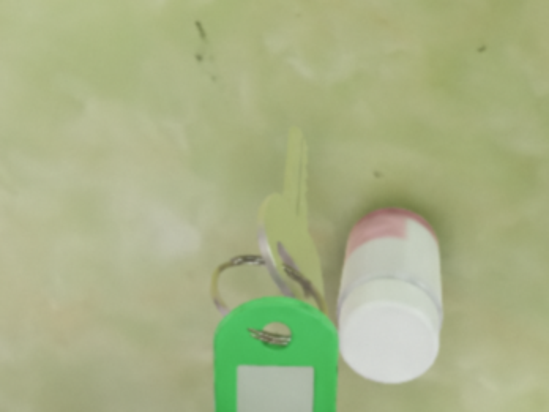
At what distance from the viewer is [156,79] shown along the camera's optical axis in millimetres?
234

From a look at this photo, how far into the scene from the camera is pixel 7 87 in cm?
24.4

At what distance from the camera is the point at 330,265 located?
25.3 centimetres

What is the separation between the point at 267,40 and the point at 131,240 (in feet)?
0.273

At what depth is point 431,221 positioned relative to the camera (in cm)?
24.1

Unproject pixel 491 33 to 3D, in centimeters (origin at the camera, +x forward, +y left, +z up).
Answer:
(21.3, -5.9, 4.7)

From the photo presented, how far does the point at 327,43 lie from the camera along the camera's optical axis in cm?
22.1

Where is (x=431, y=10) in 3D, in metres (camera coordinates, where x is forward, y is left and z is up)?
(0.213, -0.043, 0.053)

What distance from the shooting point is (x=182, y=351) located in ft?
0.914

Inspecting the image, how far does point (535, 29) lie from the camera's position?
21.1 centimetres

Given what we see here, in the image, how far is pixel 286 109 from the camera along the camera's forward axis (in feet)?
0.762
